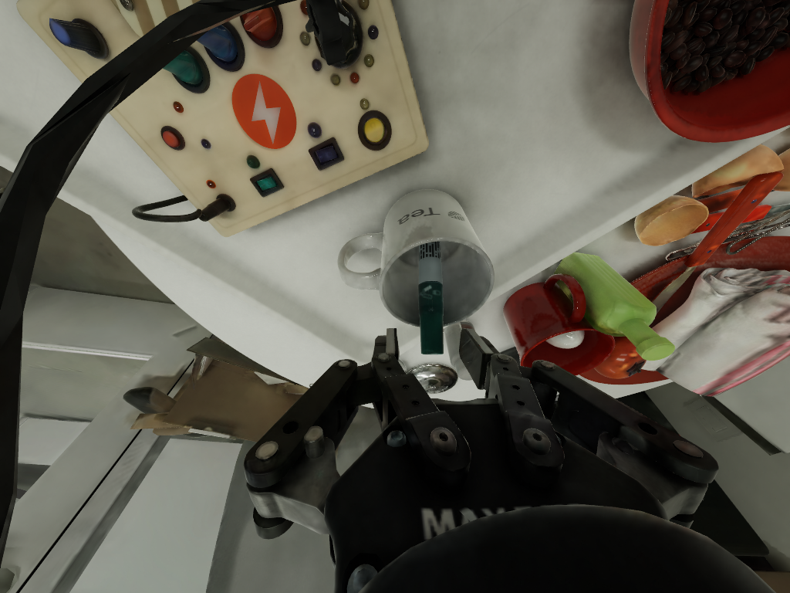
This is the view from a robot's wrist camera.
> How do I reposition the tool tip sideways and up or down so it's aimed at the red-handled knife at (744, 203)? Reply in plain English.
10.0 inches right and 3.6 inches up.
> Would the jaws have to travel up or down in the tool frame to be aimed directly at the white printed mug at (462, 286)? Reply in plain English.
To aim directly at the white printed mug at (462, 286), the end effector must shift, in its own frame, up.
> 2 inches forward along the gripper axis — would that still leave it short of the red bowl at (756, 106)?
No
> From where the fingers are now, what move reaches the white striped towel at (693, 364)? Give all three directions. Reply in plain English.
Should be 13.8 inches right, 3.5 inches down and 4.2 inches forward.
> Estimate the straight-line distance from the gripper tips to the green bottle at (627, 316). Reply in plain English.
roughly 7.0 inches
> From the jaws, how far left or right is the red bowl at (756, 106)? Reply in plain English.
Best guess: 8.1 inches right.
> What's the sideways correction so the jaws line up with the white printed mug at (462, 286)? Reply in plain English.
Maybe 1.5 inches right.
